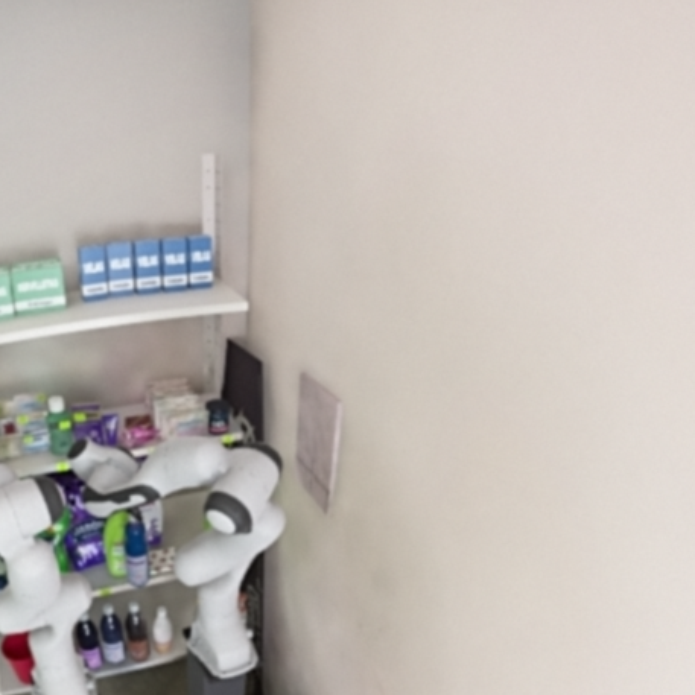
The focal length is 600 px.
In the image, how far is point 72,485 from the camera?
1778 millimetres

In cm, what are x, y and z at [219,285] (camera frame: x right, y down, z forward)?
(-38.2, -19.7, 182.4)

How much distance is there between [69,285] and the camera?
169.5 centimetres

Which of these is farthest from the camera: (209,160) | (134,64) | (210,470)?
(209,160)

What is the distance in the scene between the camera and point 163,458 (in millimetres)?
1199

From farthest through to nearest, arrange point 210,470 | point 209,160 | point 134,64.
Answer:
point 209,160
point 134,64
point 210,470

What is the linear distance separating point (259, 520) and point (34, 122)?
4.137 ft

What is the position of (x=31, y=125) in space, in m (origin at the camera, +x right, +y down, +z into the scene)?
(-0.825, -0.686, 1.476)

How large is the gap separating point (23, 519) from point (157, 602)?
1.386m

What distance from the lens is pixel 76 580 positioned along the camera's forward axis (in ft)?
3.883

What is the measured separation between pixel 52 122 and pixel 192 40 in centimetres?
47.4

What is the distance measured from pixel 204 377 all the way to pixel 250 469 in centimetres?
92.3

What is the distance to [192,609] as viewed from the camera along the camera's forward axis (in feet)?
6.999

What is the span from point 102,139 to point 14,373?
0.788 meters

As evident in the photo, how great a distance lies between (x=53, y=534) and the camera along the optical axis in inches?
62.48

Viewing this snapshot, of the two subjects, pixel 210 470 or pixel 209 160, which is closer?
pixel 210 470

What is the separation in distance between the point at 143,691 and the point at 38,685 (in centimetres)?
123.8

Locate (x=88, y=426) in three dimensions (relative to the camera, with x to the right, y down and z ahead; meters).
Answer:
(-0.755, 0.215, 1.635)

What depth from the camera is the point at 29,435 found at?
1.595m

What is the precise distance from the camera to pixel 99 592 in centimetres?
164.2

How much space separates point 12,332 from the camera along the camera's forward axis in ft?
4.503

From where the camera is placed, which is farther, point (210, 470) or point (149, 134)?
point (149, 134)
